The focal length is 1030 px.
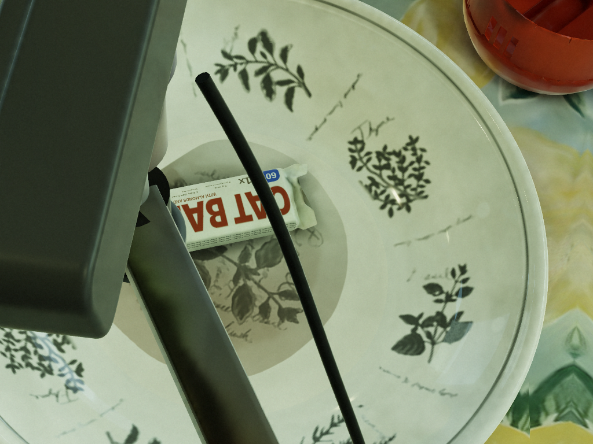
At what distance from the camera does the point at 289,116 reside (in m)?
0.640

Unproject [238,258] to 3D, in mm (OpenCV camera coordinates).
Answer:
(-34, 22, 605)

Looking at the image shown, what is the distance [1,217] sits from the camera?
0.708 feet

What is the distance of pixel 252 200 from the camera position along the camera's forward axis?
1.964 feet

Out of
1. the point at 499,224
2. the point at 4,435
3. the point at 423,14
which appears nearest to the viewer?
the point at 4,435

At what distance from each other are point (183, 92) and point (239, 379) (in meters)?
0.345

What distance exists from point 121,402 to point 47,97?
0.355 m

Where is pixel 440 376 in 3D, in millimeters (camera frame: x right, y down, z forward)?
(78, 84, 562)

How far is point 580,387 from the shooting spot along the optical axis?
59.8 centimetres

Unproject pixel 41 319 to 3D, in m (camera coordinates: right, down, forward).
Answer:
(-0.054, 0.021, 0.220)

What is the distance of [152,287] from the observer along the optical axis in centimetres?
33.2

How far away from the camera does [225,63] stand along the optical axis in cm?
63.7

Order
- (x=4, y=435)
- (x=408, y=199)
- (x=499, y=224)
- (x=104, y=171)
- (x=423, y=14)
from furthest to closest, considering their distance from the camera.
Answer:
(x=423, y=14)
(x=408, y=199)
(x=499, y=224)
(x=4, y=435)
(x=104, y=171)

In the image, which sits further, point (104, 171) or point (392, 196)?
point (392, 196)

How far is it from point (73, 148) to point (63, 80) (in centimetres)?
1.8

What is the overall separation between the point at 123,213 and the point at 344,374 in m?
0.364

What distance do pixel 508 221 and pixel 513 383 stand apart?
9.7cm

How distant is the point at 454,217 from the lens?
0.603 m

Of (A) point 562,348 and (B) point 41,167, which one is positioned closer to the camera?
(B) point 41,167

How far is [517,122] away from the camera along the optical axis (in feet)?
2.198

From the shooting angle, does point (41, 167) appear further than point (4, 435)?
No

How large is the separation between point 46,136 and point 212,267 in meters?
0.380

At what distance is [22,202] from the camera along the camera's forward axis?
217mm
